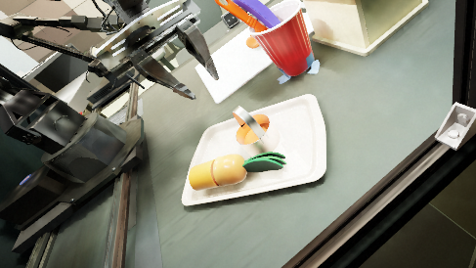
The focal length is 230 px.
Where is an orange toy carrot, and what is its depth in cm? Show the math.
Location: (237, 169)
Edges: (213, 172), (284, 158)
Span in pixels = sqrt((284 - 213)^2 + (172 - 158)^2) = 72 px
True span: about 9.5 cm
Depth = focal length * true span / span in pixels = 230 * 9.5 / 72 = 30.3 cm
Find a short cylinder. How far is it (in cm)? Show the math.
Location: (271, 138)
Edges: (240, 144), (268, 116)
Span in pixels = sqrt((268 - 240)^2 + (144 - 116)^2) = 40 px
True span: about 5.8 cm
Depth = focal length * true span / span in pixels = 230 * 5.8 / 40 = 33.4 cm
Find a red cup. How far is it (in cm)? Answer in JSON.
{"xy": [284, 35], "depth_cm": 36.3}
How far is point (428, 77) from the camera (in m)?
0.292
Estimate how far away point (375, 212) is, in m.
0.200
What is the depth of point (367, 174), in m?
0.245
